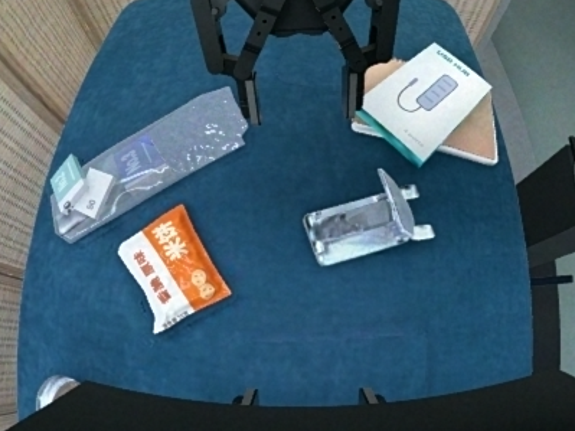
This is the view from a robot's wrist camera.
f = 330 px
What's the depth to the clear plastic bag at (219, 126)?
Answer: Around 411 millimetres
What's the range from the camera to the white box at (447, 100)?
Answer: Around 389 millimetres
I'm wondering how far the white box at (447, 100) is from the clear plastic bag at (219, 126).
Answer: Around 307 millimetres
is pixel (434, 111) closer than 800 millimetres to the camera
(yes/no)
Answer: Yes
